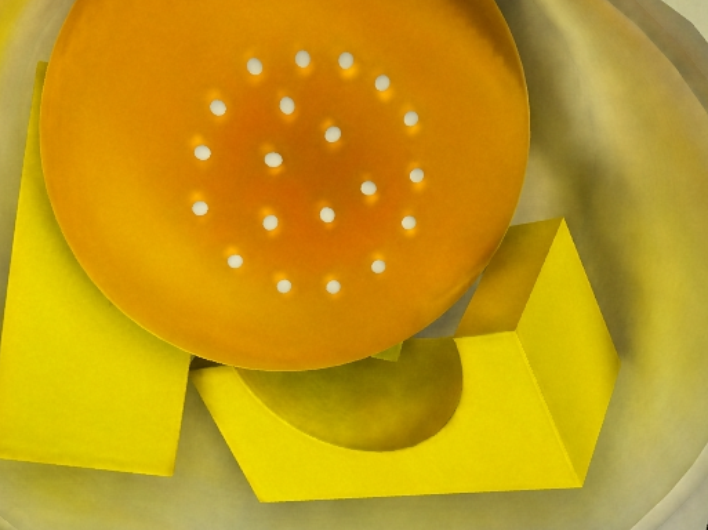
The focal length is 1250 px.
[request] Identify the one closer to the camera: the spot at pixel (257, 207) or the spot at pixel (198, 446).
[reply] the spot at pixel (257, 207)
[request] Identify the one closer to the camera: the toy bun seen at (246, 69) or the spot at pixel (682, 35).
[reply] the spot at pixel (682, 35)
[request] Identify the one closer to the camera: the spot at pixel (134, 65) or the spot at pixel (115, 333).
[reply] the spot at pixel (134, 65)
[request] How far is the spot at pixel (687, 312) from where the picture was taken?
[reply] About 0.196 m from the camera.
